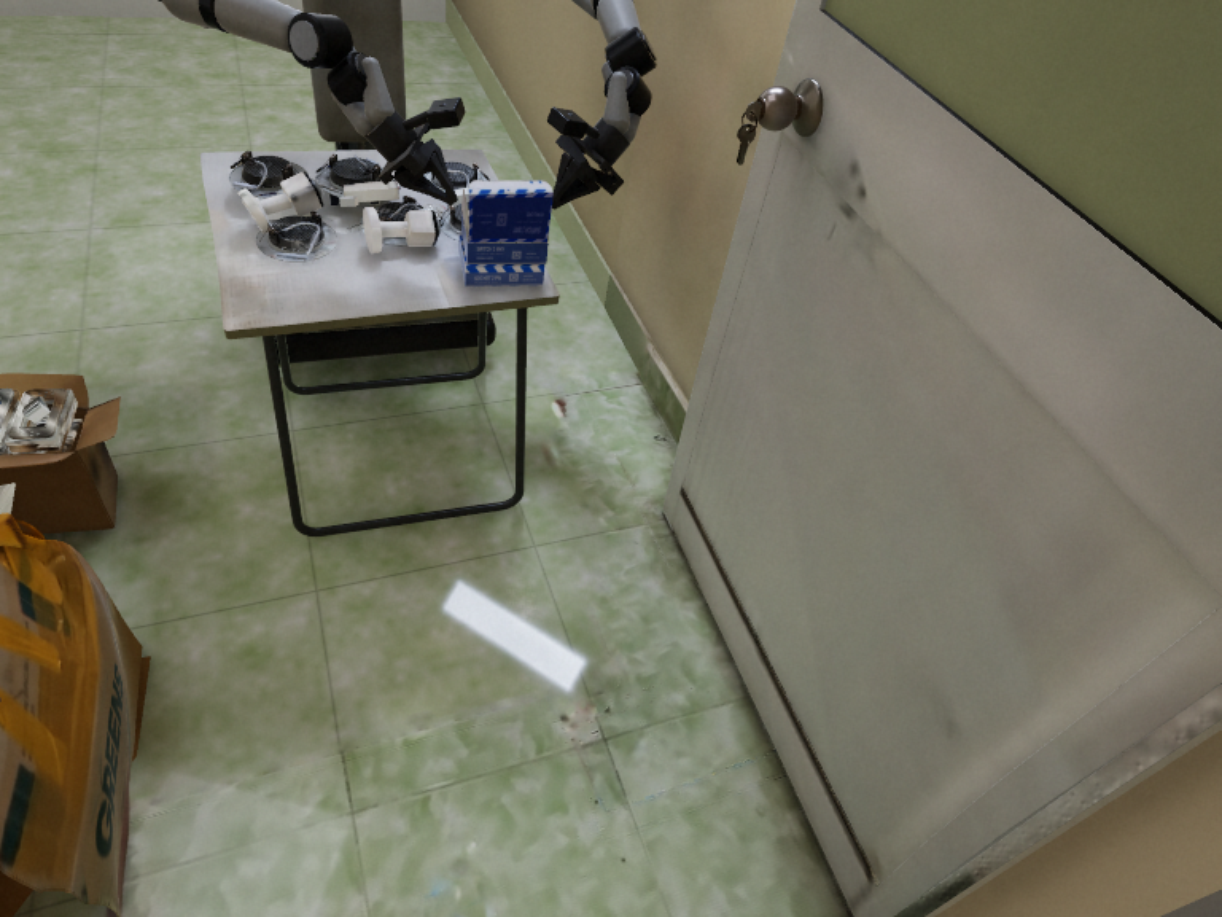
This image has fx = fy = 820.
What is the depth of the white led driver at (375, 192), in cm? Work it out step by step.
Actual size: about 8.5 cm
Opposite edges: (343, 195), (399, 191)
Apparent size = sqrt((399 - 343)^2 + (195 - 191)^2) = 56 px
Distance = focal length * actual size / apparent size = 820 * 8.5 / 56 = 124.5 cm
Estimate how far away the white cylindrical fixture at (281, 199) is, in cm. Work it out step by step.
Actual size: about 11.2 cm
Opposite edges: (250, 213), (318, 183)
Apparent size = sqrt((318 - 250)^2 + (213 - 183)^2) = 74 px
Distance = focal length * actual size / apparent size = 820 * 11.2 / 74 = 124.1 cm
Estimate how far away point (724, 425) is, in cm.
134.8
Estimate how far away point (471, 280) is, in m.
1.229
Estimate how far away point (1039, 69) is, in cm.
69.3
